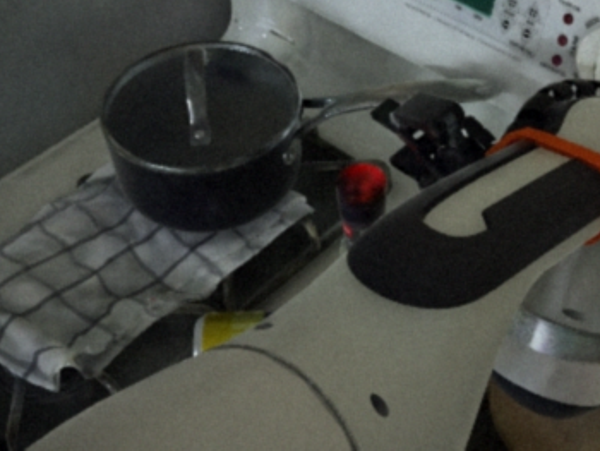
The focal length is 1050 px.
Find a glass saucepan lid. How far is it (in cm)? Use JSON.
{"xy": [180, 127], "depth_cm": 86.0}
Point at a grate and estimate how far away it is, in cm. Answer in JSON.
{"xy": [297, 266], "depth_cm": 92.9}
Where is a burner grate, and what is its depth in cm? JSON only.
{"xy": [16, 419], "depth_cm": 78.3}
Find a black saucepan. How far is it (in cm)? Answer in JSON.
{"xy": [251, 179], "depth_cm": 86.7}
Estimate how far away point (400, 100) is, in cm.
87.2
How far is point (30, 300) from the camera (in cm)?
84.2
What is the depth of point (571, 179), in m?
0.492
